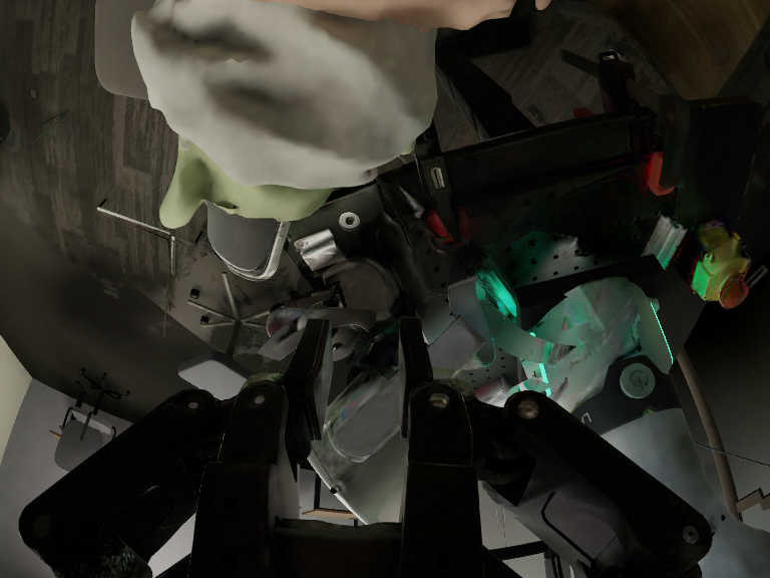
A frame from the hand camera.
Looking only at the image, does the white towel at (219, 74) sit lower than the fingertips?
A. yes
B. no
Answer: B
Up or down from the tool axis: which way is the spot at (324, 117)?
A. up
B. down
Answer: A
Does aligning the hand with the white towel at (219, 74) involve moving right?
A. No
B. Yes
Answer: A
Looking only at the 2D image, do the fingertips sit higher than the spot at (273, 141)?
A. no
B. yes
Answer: A
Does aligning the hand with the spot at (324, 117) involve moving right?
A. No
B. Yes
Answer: A
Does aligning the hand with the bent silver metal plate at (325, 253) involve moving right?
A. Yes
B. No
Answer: B
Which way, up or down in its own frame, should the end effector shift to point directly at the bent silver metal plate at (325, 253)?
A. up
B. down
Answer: B
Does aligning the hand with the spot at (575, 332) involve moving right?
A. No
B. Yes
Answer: B
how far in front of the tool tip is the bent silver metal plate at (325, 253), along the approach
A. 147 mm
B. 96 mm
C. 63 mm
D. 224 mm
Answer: D
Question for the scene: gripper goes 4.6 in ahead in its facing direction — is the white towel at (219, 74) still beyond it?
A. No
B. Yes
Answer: A
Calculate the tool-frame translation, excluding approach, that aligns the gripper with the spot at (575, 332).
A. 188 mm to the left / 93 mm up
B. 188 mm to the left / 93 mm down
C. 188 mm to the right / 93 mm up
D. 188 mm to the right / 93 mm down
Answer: D
